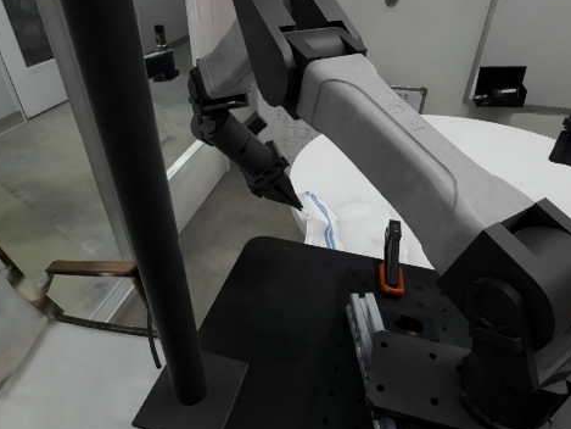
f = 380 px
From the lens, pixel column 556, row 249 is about 0.220 meters away.
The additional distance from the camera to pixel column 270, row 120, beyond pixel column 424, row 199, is 1.913 meters.
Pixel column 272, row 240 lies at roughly 0.518 meters from the camera.
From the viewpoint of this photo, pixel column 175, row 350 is 0.283 meters away.
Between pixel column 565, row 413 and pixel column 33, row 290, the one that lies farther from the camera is pixel column 33, row 290.
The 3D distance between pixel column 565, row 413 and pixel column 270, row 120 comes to 2.038 meters.
